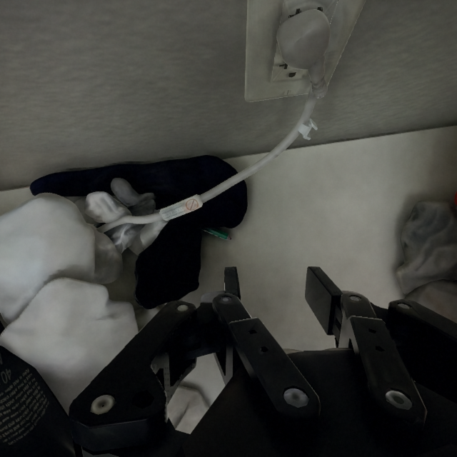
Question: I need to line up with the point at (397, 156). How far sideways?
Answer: 182 millimeters right.

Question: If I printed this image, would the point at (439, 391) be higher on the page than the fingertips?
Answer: Nope.

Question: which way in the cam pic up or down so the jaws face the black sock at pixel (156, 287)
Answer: Down.

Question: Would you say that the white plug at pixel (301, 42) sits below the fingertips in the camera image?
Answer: Nope.

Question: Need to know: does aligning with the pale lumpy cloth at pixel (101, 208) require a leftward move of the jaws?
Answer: Yep.

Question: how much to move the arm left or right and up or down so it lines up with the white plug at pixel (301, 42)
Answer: 17 millimeters right, then 134 millimeters up.

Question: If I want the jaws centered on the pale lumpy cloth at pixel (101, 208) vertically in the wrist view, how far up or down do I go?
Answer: 22 millimeters up.

